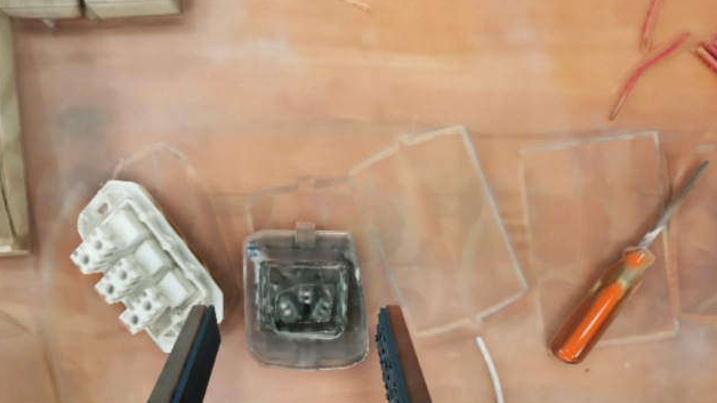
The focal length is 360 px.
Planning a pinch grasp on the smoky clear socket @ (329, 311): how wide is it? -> ~7 centimeters
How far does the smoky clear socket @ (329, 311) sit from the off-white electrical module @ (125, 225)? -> ~12 centimeters
